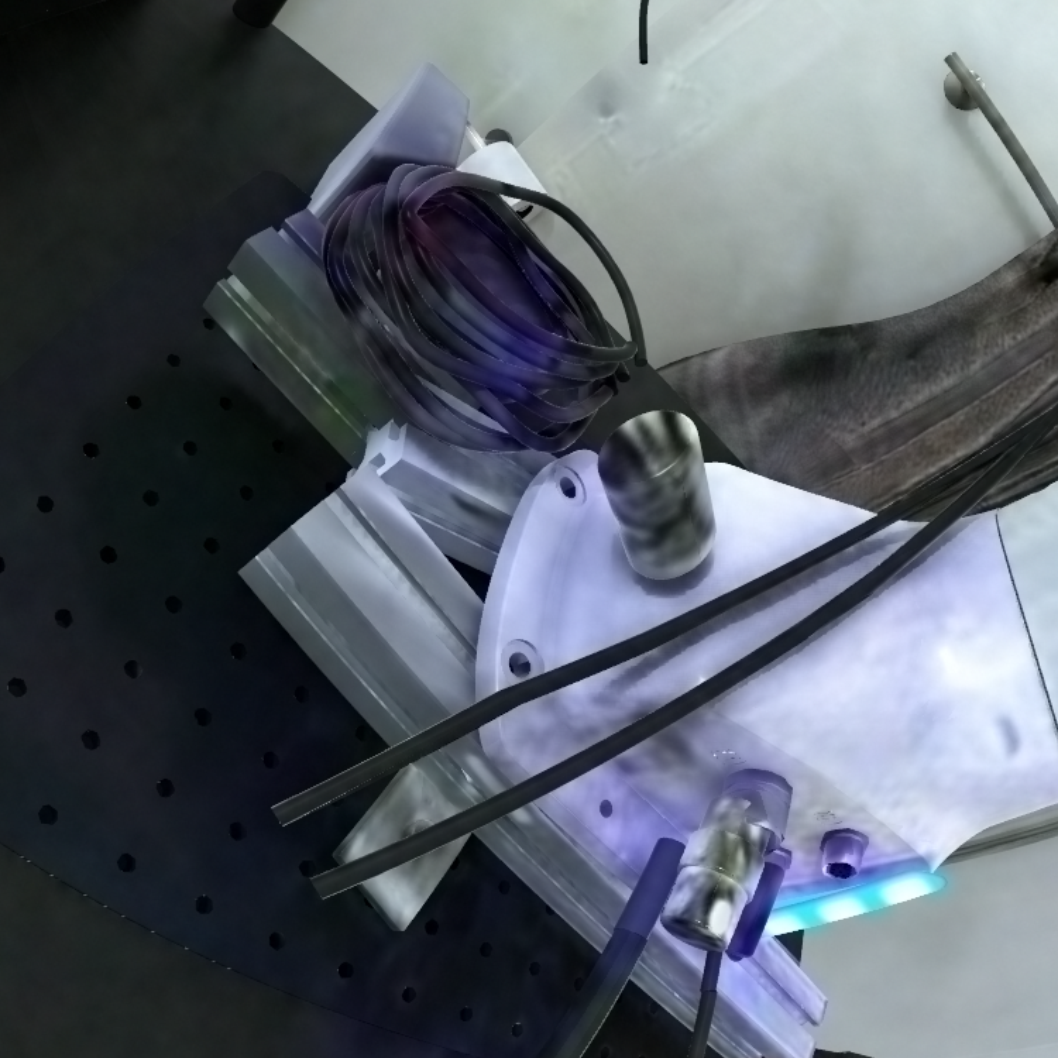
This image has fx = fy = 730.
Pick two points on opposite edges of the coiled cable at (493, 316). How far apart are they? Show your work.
Physical size: about 11.9 cm
Edges: (395, 169), (576, 439)
Apparent size = sqrt((576 - 395)^2 + (439 - 169)^2) = 325 px
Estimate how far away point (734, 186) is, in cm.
89.9
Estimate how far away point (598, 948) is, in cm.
24.4
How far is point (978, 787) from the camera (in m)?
0.18
